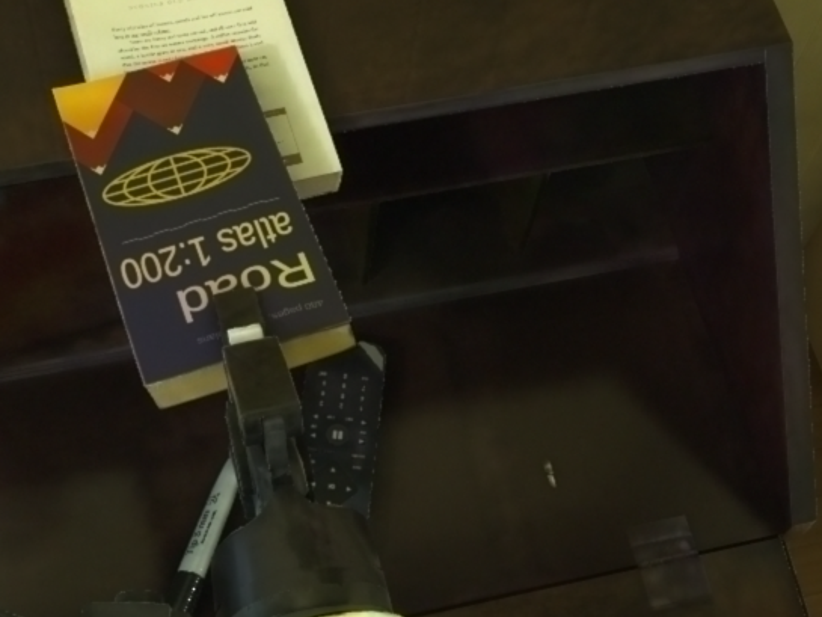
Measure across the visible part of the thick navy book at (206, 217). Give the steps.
Physical span ≈ 10.6 cm
Opposite edges: (102, 251), (295, 189)
Apparent span = √((295 - 102)² + (251 - 189)²) = 203 px
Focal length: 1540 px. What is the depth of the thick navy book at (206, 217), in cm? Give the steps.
Distance from the camera = focal length · physical span / apparent span = 1540 · 10.6 / 203 = 80.4 cm
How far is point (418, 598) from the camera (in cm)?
102.5
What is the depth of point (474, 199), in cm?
118.3
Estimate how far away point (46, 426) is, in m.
1.073
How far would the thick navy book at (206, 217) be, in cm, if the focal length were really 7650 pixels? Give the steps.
Distance from the camera = focal length · physical span / apparent span = 7650 · 10.6 / 203 = 399.5 cm
